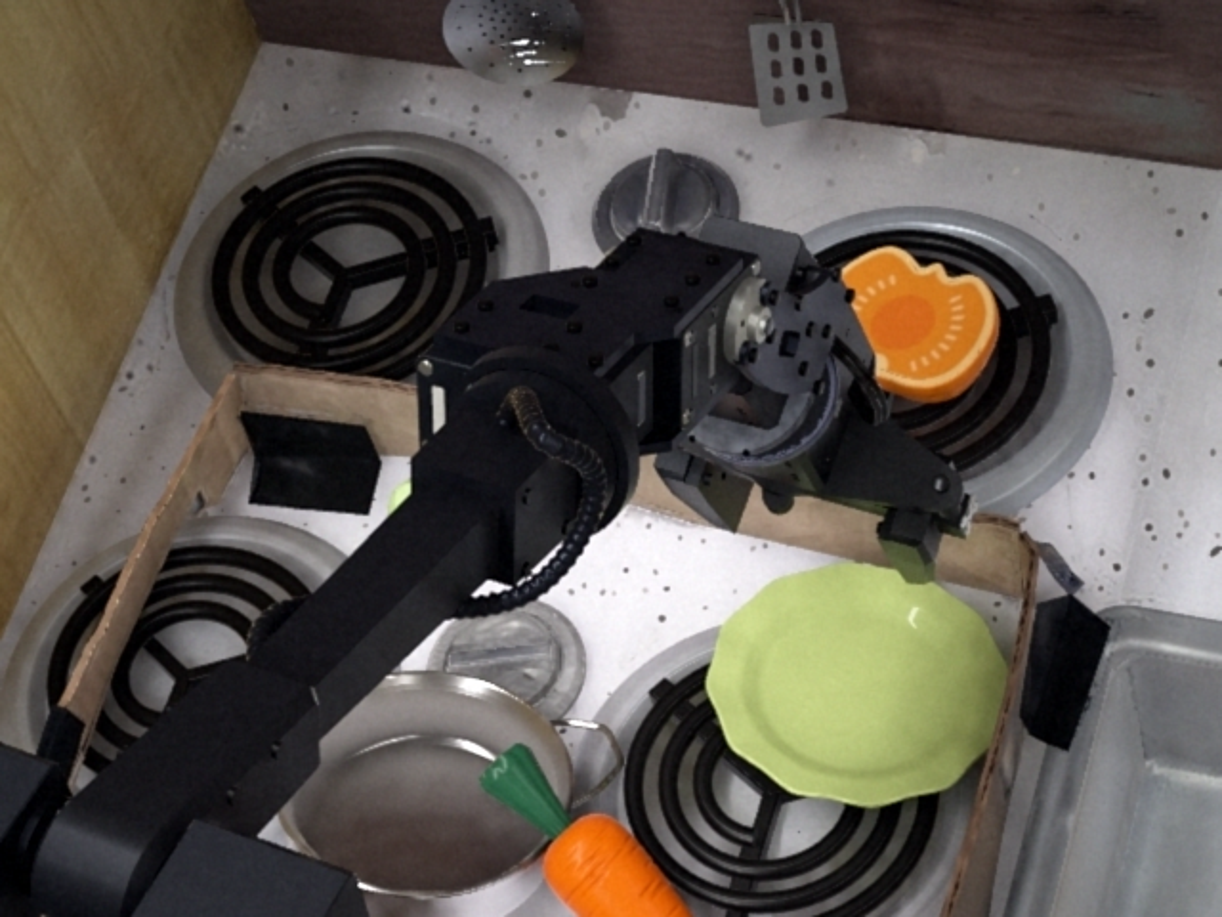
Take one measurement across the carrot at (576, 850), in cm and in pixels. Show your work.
Actual size ≈ 2.8 cm
Edge pixels: (544, 877), (616, 819)
Size in the image = √((616 - 544)² + (877 - 819)²) = 92 px
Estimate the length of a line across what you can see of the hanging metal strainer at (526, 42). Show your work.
Actual size ≈ 5.0 cm
Edge pixels: (446, 42), (583, 42)
Size in the image = 583 - 446 = 137 px
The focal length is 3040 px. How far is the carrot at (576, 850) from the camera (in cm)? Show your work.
Distance = focal length × actual size / size in the image = 3040 × 2.8 / 92 = 92.5 cm
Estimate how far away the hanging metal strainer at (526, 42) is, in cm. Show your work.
Distance = focal length × actual size / size in the image = 3040 × 5.0 / 137 = 110.9 cm
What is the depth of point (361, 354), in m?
1.071
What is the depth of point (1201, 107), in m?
1.046
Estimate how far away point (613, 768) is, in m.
0.963
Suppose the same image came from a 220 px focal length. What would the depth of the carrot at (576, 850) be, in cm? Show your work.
Distance = focal length × actual size / size in the image = 220 × 2.8 / 92 = 6.7 cm
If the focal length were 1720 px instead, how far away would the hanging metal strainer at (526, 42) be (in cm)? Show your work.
Distance = focal length × actual size / size in the image = 1720 × 5.0 / 137 = 62.8 cm
